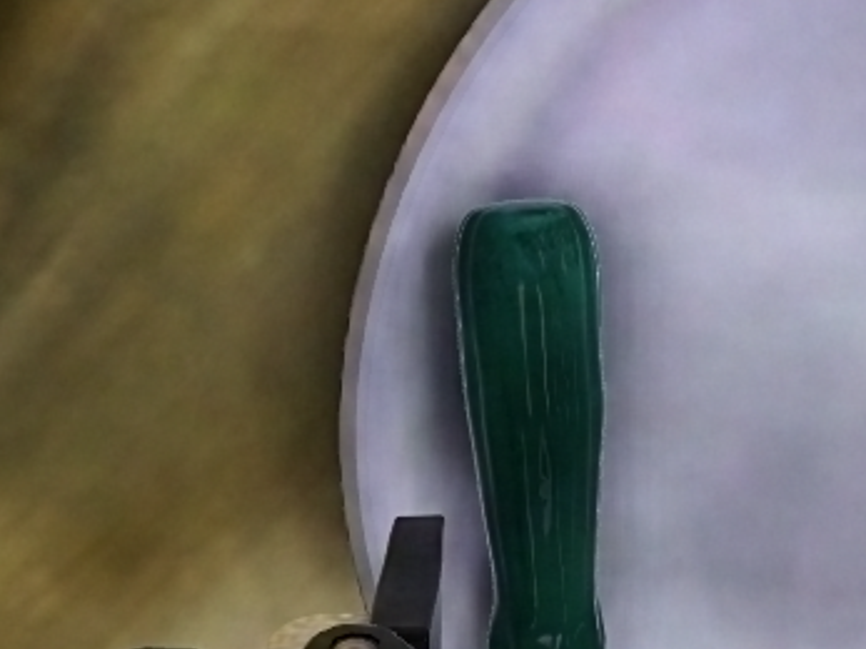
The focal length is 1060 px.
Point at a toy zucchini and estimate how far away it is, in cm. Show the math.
Location: (540, 510)
Edge pixels: (476, 480), (601, 475)
Size in the image = sqrt((601 - 476)**2 + (480 - 475)**2) = 125 px
Real size ~ 2.2 cm
Distance = focal length * real size / size in the image = 1060 * 2.2 / 125 = 18.7 cm
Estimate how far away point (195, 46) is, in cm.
19.2
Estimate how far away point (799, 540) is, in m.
0.211
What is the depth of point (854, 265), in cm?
19.7
